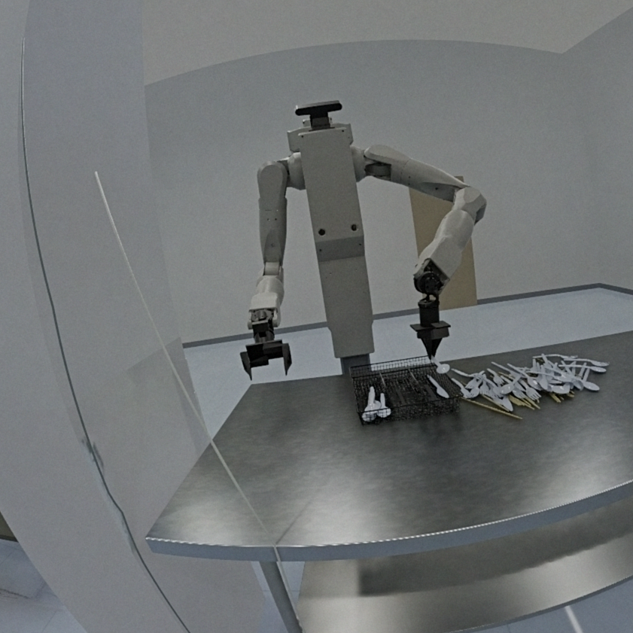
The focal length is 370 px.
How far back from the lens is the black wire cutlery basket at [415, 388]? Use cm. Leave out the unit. 97.2
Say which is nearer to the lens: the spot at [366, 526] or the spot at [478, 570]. spot at [366, 526]
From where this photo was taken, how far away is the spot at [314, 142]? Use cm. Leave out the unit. 126.3
